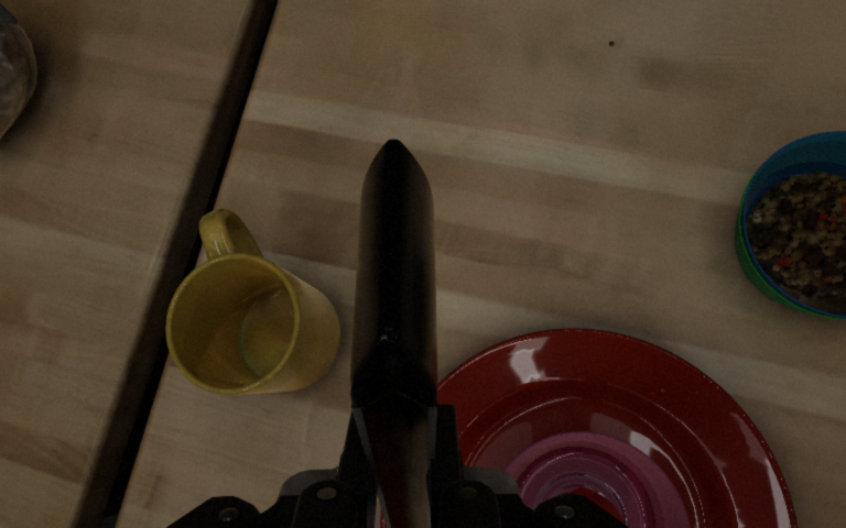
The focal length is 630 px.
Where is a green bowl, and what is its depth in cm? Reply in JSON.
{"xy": [747, 268], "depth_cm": 41.7}
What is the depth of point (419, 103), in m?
0.51
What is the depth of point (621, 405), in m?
0.43
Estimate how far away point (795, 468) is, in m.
0.41
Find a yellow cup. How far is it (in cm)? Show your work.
Pixel: (212, 322)
Endpoints: (188, 275), (308, 385)
Apparent size = sqrt((308 - 188)**2 + (385 - 275)**2) = 163 px
True size ~ 11.3 cm
Distance = focal length * true size / apparent size = 630 * 11.3 / 163 = 43.7 cm
